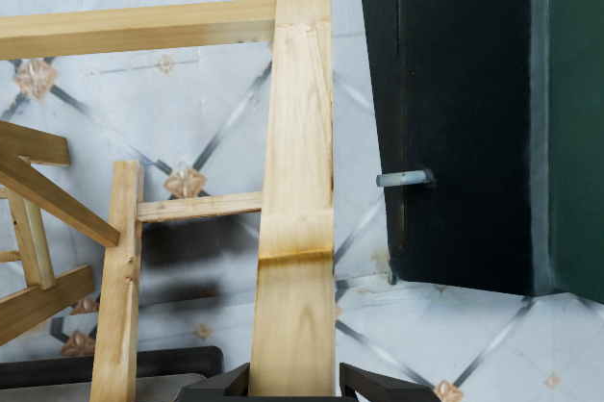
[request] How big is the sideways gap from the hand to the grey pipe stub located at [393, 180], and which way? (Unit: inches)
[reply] right by 7.3 inches
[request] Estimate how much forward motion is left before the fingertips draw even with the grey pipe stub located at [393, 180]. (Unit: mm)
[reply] 322 millimetres
